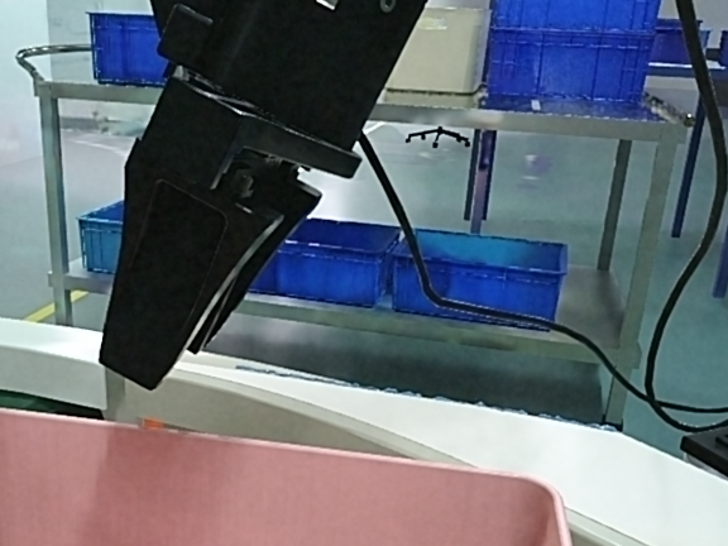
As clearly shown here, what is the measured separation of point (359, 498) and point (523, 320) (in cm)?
16.5

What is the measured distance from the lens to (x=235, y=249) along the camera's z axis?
230 millimetres

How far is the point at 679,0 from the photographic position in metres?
0.295

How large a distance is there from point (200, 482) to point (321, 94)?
0.151 meters

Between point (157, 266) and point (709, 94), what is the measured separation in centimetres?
22.7

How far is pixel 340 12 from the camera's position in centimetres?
24.2

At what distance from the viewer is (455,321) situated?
2026mm

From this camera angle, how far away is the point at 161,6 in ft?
0.824

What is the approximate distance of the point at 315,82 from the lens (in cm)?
24.6

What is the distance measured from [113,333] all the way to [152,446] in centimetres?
7.0

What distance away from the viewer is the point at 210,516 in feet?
1.005

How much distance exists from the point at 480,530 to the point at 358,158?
0.139m

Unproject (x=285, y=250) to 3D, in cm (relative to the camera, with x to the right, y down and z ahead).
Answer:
(-20.1, -5.4, 208.7)

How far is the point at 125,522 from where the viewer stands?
0.311 metres

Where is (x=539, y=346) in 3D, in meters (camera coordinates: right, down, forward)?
(0.402, 0.174, 1.950)

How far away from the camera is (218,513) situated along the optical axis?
1.003ft

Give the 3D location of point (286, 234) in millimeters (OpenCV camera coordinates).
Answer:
(-29, -14, 308)
